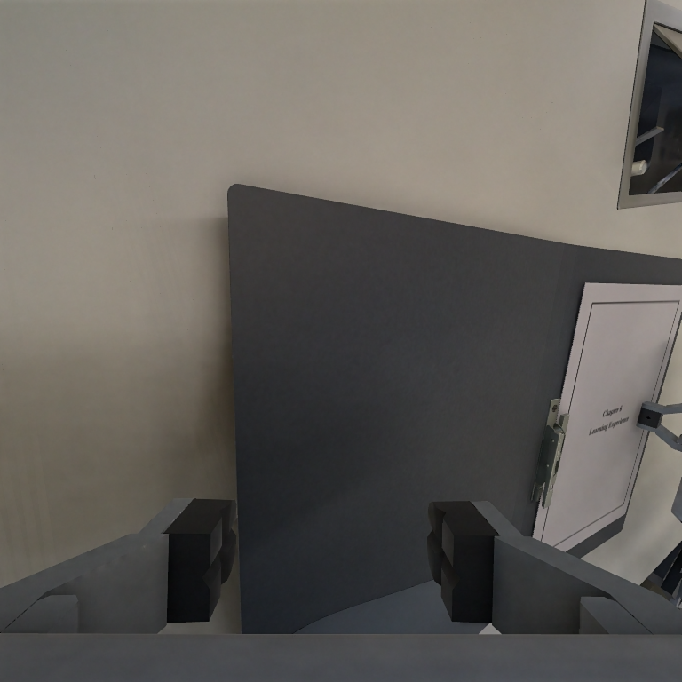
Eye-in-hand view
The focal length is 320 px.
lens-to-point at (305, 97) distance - 13.9 cm.
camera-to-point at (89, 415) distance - 12.8 cm.
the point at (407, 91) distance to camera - 16.0 cm.
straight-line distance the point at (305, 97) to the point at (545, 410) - 29.4 cm.
